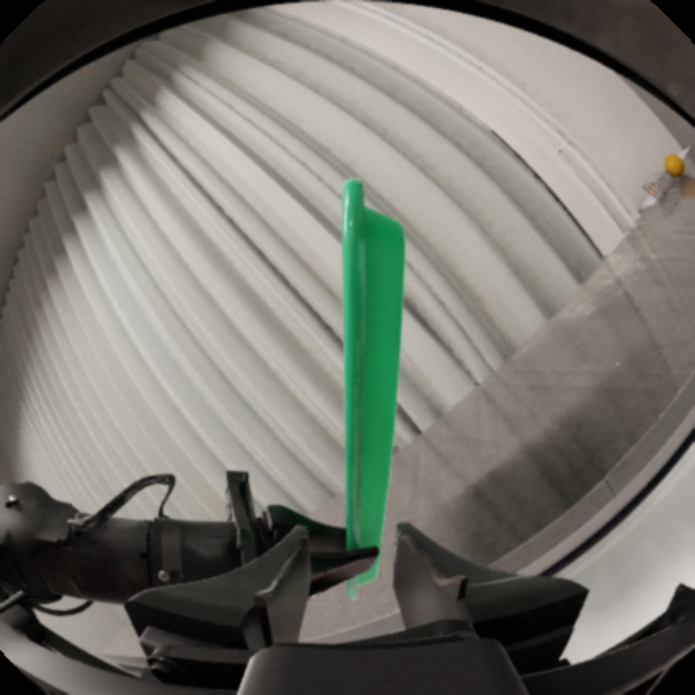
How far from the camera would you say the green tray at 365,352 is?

The estimated depth of the green tray at 365,352 from the camera is 136 mm.

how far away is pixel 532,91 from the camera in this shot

The estimated depth of pixel 532,91 from the camera is 690 mm.

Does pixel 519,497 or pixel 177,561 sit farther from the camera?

Of pixel 519,497 and pixel 177,561, the more distant from the viewpoint is pixel 519,497.

